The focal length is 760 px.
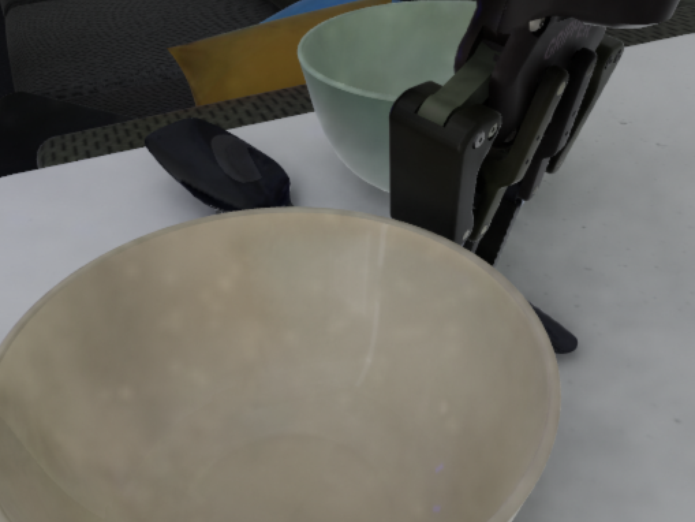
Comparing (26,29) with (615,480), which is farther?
(26,29)

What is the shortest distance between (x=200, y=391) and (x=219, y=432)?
0.016 meters

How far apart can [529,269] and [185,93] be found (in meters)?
0.891

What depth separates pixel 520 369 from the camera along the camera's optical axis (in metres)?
0.210

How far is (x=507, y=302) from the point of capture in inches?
8.65

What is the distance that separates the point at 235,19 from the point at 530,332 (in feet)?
4.369

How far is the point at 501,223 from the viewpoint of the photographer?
318 mm

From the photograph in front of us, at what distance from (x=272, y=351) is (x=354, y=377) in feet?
0.103

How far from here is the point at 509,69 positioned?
0.229 m

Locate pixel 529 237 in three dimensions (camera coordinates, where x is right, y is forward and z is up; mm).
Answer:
(90, 376, 12)

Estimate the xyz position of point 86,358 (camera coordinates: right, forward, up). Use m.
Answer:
(-0.082, 0.235, -0.031)

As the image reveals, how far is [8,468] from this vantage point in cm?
18.5

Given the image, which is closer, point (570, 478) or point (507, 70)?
point (507, 70)

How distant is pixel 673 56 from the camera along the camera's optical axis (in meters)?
0.568

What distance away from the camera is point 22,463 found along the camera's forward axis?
0.195m

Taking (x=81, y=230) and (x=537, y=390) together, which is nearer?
(x=537, y=390)

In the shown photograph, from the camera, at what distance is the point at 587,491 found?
0.826 ft

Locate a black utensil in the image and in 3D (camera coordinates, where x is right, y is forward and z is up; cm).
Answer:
(217,171), at (-7.1, 41.1, 4.9)
